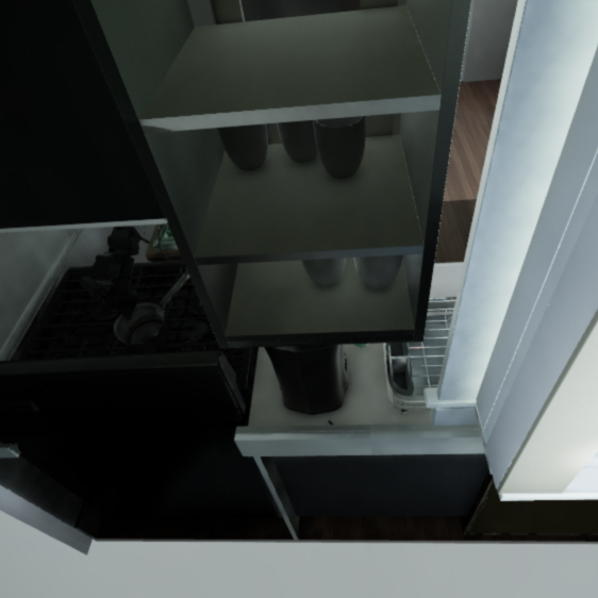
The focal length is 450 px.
Estimate how far from the lens the gas stove seen at 64,282 is. A rough figure will do.
about 5 ft

Find the difference in distance from the camera, point 222,462 versus the dish rack seen at 403,364. A rough figure will do.
about 1 ft

Need depth of point 212,442 from the camera. A rough figure will do.
about 5 ft

Give me the range from the camera to the silver pot seen at 150,316. A rough figure will do.
about 5 ft

Compared to point 242,170, how much farther from the lens is point 388,383? A rough figure will do.
about 1 ft

I need to know: is point 239,100 over 3 ft from the camera? Return a boolean.
false

depth of point 199,306 relative to point 464,462, how much more
A rough figure will do.
about 1 ft

